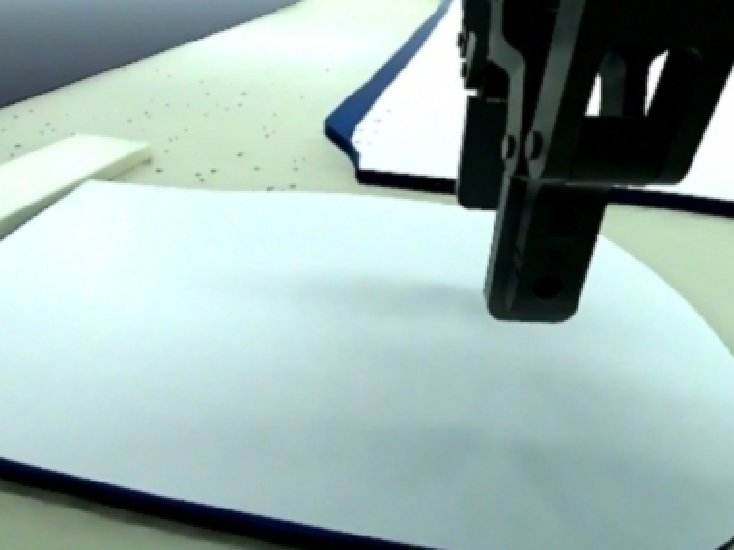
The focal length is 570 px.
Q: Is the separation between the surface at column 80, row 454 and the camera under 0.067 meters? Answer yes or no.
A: no
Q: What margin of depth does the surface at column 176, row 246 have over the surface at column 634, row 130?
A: 0.143 meters
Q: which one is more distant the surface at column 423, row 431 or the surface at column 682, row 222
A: the surface at column 682, row 222
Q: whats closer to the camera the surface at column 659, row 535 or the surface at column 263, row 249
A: the surface at column 659, row 535
